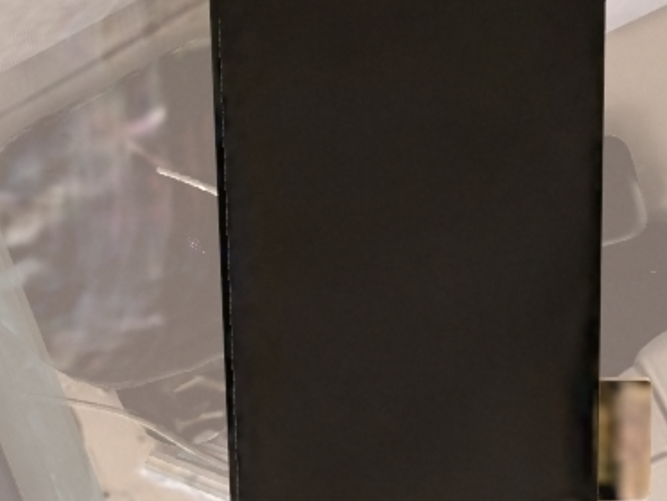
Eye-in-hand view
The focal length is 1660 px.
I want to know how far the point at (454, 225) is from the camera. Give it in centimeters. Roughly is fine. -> 17 centimeters
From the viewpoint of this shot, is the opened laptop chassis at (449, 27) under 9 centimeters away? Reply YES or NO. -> NO
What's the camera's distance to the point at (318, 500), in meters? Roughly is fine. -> 0.17 meters
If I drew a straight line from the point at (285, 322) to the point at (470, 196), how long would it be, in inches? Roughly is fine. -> 1 inch
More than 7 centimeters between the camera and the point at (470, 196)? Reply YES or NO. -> YES
